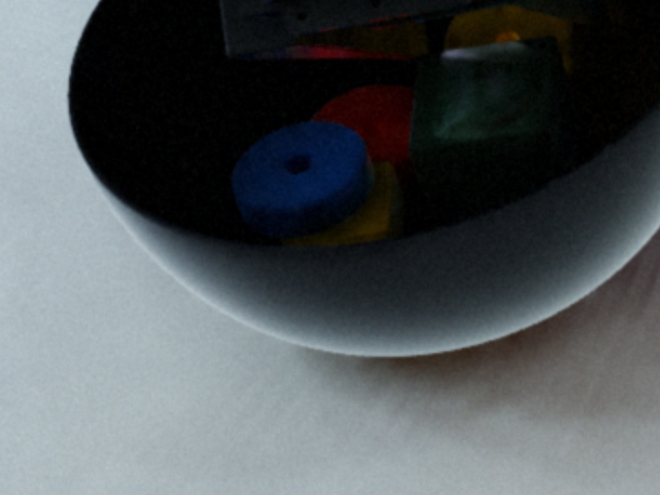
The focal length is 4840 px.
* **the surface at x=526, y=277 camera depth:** 3.9 ft.
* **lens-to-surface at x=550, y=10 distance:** 4.0 ft.
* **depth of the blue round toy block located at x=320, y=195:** 4.1 ft.
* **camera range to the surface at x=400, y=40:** 4.2 ft.
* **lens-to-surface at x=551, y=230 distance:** 3.8 ft.
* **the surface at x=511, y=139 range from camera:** 4.0 ft.
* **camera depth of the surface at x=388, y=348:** 3.9 ft.
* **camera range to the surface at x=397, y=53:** 4.2 ft.
